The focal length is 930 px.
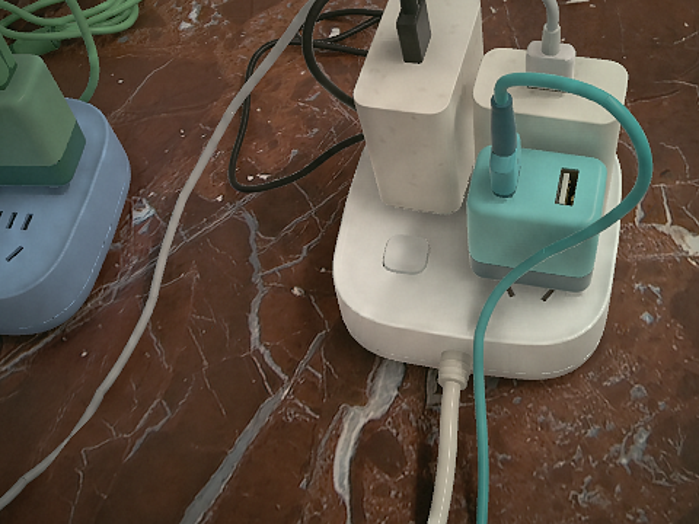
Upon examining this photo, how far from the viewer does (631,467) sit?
1.009 feet

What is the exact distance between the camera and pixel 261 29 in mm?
440

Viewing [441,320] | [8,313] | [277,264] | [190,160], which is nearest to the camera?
[441,320]

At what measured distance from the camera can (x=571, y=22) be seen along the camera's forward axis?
0.42 m

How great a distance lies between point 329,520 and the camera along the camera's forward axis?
0.31 meters

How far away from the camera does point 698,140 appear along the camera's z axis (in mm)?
374

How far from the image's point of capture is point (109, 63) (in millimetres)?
441

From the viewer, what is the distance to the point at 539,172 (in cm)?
28.1

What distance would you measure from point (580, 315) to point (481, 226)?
0.166 feet

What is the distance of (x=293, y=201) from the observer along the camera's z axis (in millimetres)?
384

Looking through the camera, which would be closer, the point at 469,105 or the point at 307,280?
the point at 469,105

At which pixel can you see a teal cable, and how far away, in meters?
[596, 227], 0.261 meters

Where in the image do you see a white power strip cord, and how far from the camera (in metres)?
(446,475), 0.299 metres

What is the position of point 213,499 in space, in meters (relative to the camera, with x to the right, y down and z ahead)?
(-0.047, 0.082, 0.322)

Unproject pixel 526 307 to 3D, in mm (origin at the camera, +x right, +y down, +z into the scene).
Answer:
(59, 15, 310)

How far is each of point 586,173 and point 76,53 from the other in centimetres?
27.2

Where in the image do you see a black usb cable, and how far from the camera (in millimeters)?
[316,15], 267 millimeters

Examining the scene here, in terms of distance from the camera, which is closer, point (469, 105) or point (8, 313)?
point (469, 105)

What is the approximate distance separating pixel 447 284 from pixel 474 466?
0.205 feet

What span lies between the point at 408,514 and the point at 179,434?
8.7cm

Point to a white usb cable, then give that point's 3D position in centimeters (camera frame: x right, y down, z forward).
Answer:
[286,41], at (-2.2, -7.5, 31.9)
